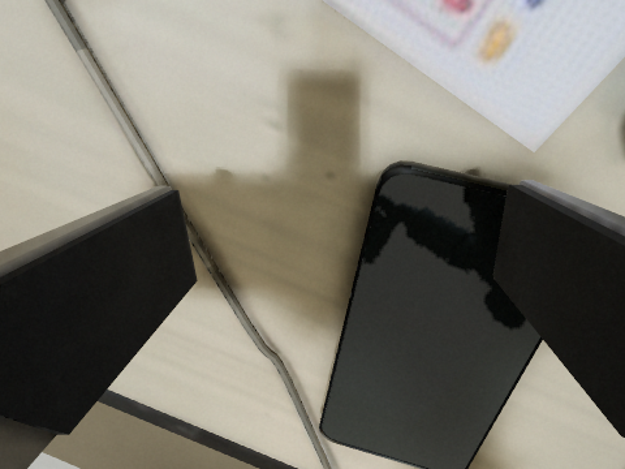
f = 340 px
(1) How far is it from the long thin cord @ 73,38 over to the spot at 258,228? [centimeters] Leave out the unit.
Solution: 9.8
(2) How far does the long thin cord @ 73,38 lie from the point of view of this shot? [centimeters] Leave out the unit.
Solution: 13.5
(3) What's the depth to the spot at 270,197? [centimeters] Leave out the unit.
Solution: 14.9
